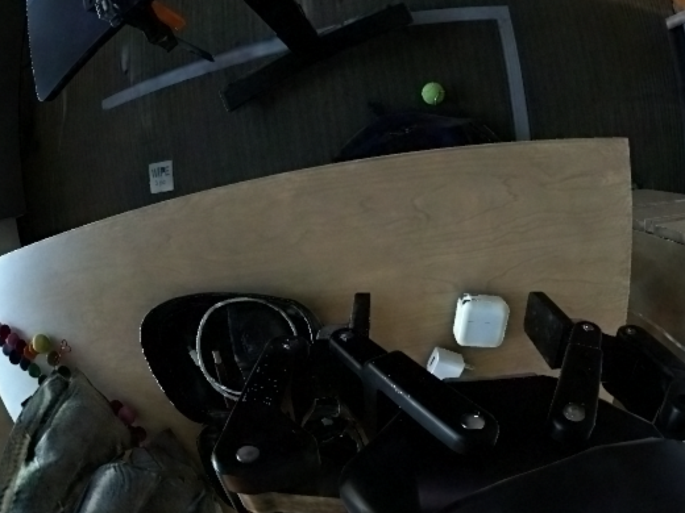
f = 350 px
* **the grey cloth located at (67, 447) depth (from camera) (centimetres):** 30
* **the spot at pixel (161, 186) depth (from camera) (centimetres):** 113
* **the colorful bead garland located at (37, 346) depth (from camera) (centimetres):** 41
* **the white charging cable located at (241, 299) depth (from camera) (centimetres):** 31
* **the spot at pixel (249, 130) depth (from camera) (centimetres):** 105
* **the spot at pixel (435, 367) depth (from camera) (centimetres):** 31
